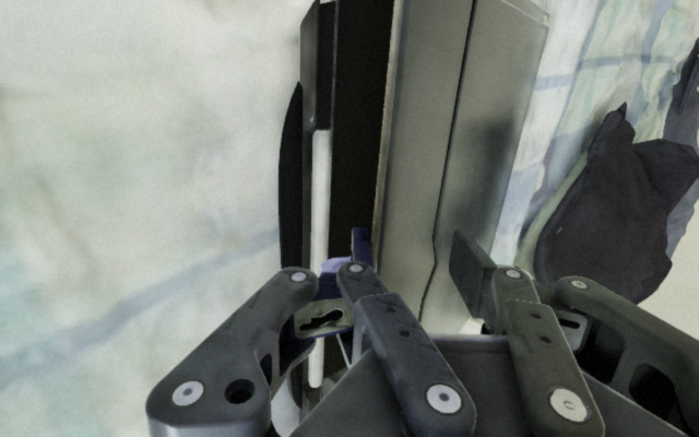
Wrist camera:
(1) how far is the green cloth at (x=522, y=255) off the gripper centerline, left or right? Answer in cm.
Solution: Right 17.1 cm.
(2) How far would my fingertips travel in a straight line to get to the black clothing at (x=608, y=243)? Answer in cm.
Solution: 40.5 cm.
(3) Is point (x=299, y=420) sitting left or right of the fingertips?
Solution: Left.
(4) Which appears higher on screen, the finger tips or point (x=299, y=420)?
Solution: The finger tips.
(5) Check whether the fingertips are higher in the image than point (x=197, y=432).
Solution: Yes.
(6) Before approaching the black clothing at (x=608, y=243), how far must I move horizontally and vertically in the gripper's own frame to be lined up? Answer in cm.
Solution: Right 29.3 cm, down 11.9 cm.
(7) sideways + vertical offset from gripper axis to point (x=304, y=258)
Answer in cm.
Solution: Left 5.0 cm, down 1.5 cm.
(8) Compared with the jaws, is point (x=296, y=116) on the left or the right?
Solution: Left.
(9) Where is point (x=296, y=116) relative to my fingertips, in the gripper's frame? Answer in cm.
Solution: Left 5.0 cm, up 5.7 cm, forward 1.2 cm.
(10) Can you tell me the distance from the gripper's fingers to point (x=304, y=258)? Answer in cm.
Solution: 5.6 cm.
